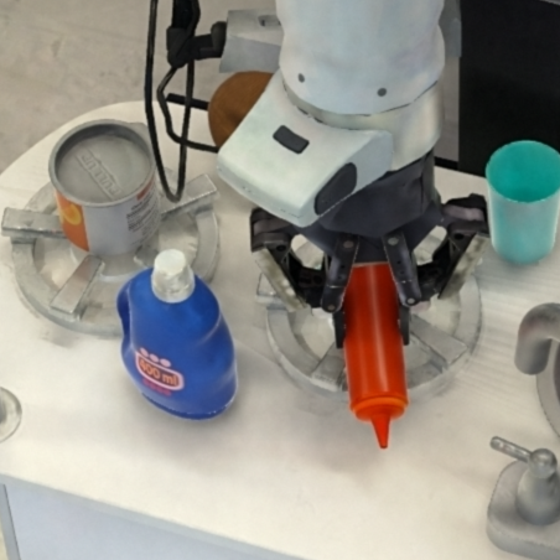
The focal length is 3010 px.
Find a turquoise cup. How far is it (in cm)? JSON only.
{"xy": [523, 201], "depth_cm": 187.0}
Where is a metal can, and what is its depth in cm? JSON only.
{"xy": [82, 227], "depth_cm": 184.3}
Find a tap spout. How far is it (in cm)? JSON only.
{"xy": [545, 321], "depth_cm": 164.7}
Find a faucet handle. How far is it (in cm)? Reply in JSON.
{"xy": [534, 496], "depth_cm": 171.8}
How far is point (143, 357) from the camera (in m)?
1.778
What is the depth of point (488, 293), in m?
1.852
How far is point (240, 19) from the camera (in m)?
1.712
